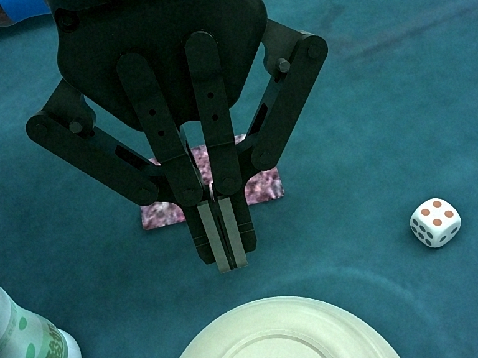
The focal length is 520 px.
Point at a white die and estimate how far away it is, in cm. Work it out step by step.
Pixel: (424, 225)
Edge pixels: (418, 238), (451, 206)
Apparent size = sqrt((451 - 418)**2 + (238 - 206)**2) = 46 px
Physical size ~ 2.3 cm
Depth = focal length * physical size / apparent size = 520 * 2.3 / 46 = 26.0 cm
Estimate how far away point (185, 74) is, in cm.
20.3
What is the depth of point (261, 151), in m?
0.22
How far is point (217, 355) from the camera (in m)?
0.19
